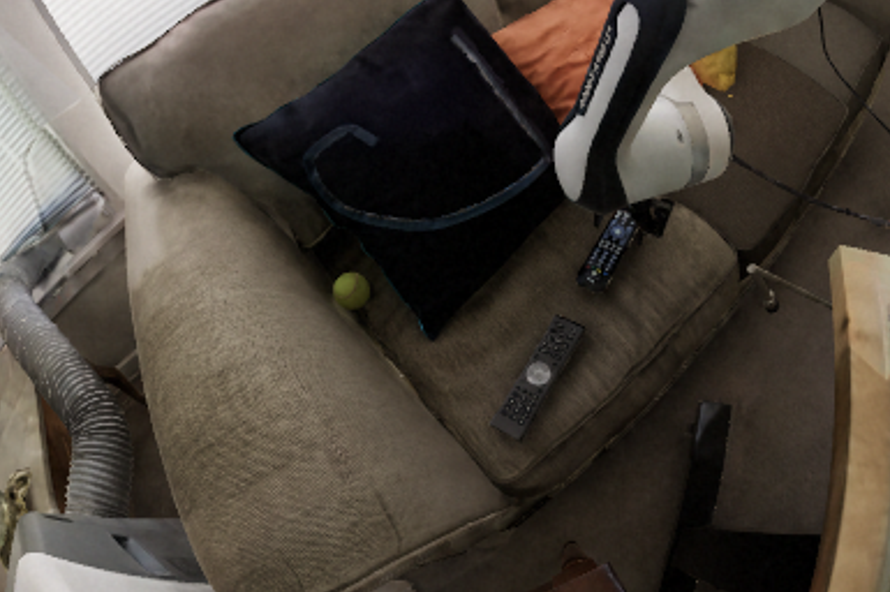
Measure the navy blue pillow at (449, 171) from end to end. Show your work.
Physical span ≈ 37.2 cm
Endpoints: (344, 66), (521, 244)
Apparent span = √((521 − 344)² + (244 − 66)²) = 251 px
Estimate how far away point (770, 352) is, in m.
0.978
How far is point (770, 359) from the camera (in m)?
0.968
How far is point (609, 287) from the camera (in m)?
0.667
